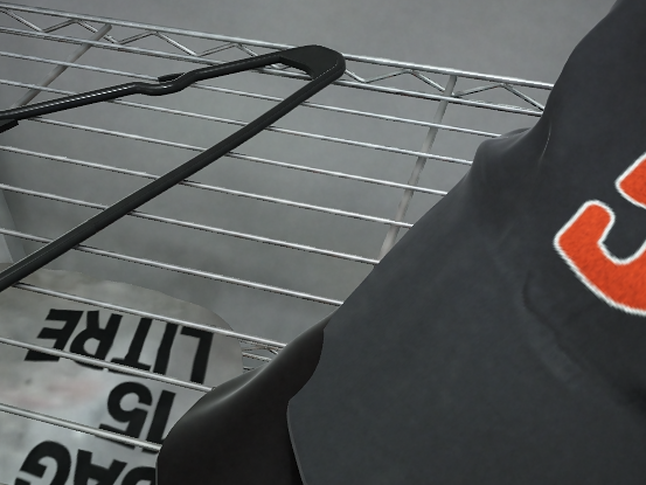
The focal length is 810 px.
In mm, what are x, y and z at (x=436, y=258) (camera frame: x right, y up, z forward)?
(34, -5, 238)

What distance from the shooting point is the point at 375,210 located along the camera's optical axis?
926 millimetres

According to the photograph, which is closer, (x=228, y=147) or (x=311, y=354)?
(x=311, y=354)

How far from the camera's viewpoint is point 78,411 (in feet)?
2.106

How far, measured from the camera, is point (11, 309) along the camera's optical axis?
73.4cm

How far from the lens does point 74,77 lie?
2.843 ft

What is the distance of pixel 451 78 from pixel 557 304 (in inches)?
12.51

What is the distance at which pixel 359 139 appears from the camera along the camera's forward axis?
865 millimetres

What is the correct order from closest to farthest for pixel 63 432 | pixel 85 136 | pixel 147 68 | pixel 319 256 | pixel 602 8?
pixel 63 432, pixel 602 8, pixel 147 68, pixel 85 136, pixel 319 256

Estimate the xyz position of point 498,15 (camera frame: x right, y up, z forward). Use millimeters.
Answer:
(165, 213, 751)

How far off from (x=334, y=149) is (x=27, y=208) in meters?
0.398

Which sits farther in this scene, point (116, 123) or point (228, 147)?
point (116, 123)

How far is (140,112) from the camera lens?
884mm

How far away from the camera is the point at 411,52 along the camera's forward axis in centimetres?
78.9

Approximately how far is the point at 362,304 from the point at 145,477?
1.325 feet

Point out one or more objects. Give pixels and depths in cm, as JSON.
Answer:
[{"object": "clothes hanger", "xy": [304, 57], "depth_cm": 50.2}]

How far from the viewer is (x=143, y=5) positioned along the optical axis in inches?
31.46
